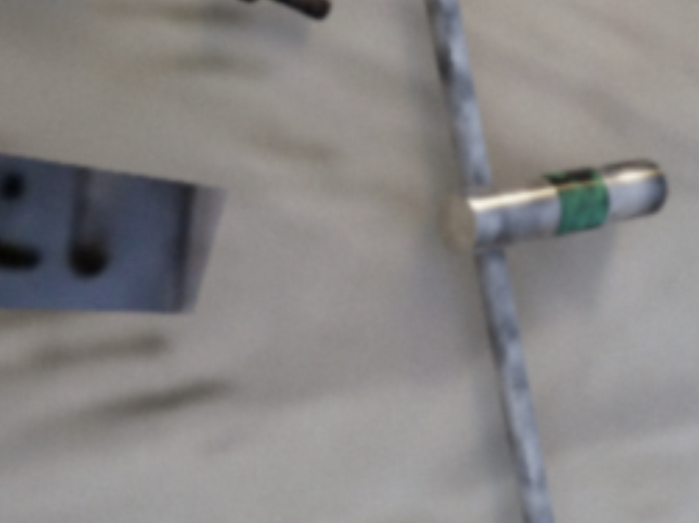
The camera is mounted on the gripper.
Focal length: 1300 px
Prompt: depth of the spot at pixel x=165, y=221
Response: 0.197 meters

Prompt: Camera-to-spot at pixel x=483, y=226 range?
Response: 0.288 meters

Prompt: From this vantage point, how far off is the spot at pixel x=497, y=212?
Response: 0.291 meters

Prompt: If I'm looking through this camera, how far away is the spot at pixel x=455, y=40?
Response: 0.291 meters

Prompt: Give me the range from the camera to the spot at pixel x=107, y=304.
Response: 0.193 meters

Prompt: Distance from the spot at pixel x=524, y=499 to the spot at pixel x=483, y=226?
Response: 0.071 meters

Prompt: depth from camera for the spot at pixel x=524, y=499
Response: 0.314 meters

